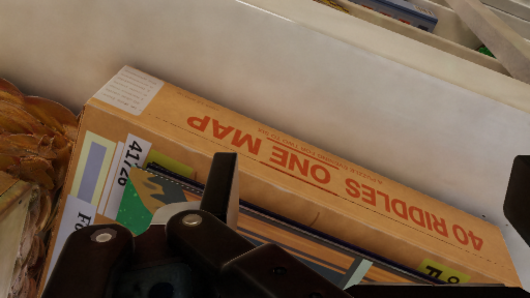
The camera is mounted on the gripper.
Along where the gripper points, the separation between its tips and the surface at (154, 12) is 5.0 inches.
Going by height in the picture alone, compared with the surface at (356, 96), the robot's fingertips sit lower.
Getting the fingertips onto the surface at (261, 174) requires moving 1.5 inches left, 1.7 inches down and 2.9 inches forward.
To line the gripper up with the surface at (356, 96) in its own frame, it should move 0.6 inches right and 0.6 inches down.
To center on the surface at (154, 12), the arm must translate left.
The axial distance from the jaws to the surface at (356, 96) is 4.6 inches.
